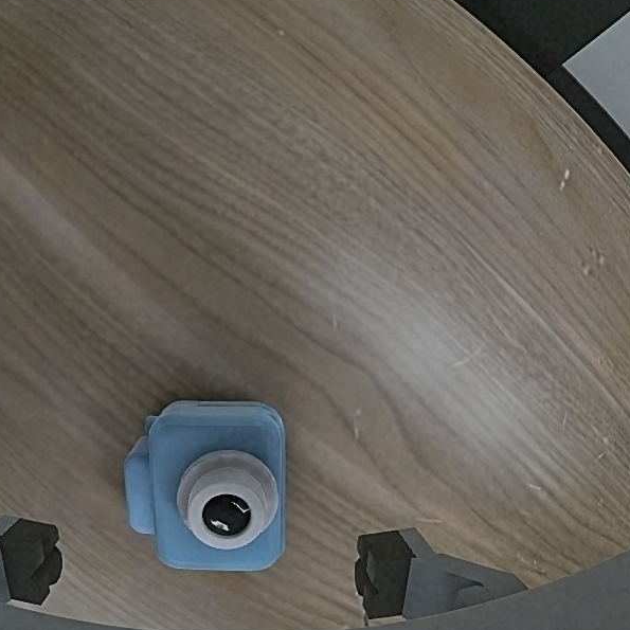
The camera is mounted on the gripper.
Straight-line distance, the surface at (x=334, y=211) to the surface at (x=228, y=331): 7 cm.
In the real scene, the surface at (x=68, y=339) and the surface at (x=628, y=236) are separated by 28 cm, point to point.
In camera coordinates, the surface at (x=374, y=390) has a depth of 19 cm.
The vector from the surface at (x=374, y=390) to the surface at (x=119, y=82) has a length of 17 cm.
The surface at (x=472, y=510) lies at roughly 20 cm from the camera.
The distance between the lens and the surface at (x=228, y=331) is 18 cm.
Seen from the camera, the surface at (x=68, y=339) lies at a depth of 17 cm.
